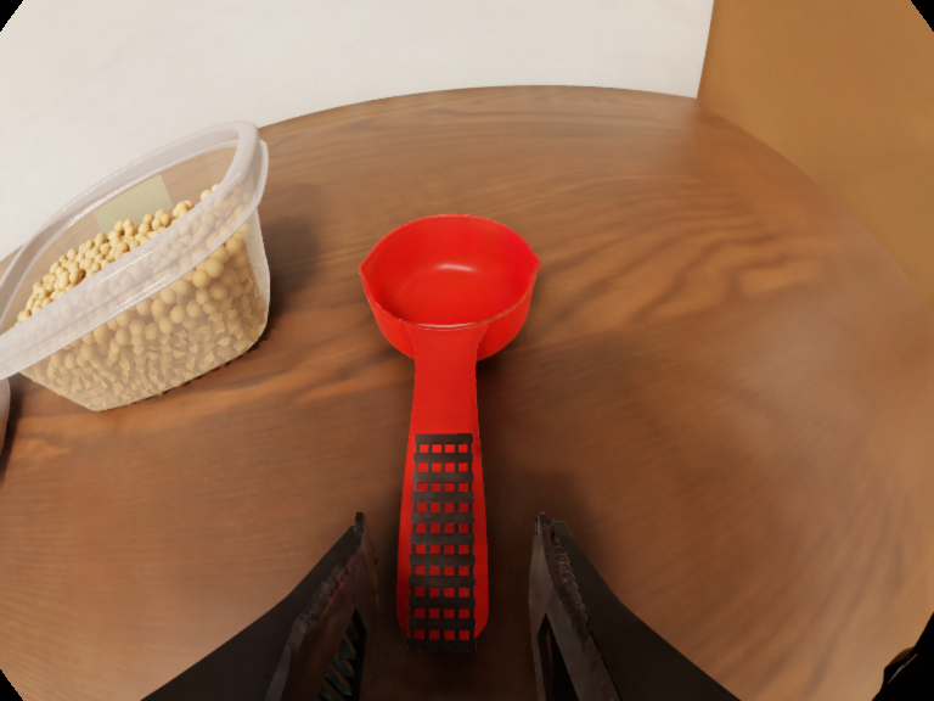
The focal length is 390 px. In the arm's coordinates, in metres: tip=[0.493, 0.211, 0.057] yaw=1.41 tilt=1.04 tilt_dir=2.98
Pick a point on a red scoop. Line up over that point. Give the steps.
Red scoop: at (418, 279)
Going straight down, the gripper lands at: (454, 550)
Offset right in the picture ≈ -0.017 m
Offset up in the picture ≈ 0.114 m
Picture right, in the arm's axes = (cos(yaw), sin(yaw)) = (cos(1.41), sin(1.41)) = (0.160, 0.987)
Picture up, in the arm's axes = (-sin(yaw), cos(yaw)) = (-0.987, 0.160)
Move = offset right × picture right + offset up × picture up = -0.017 × (0.160, 0.987) + 0.114 × (-0.987, 0.160) = (-0.115, 0.001) m
New position = tip + move = (0.493, 0.211) + (-0.115, 0.001) = (0.378, 0.212) m
Length of the move = √((-0.115)² + 0.001²) = 0.115 m
Lined up to begin with (within 0.02 m)? 0.115 ≥ 0.02, so no
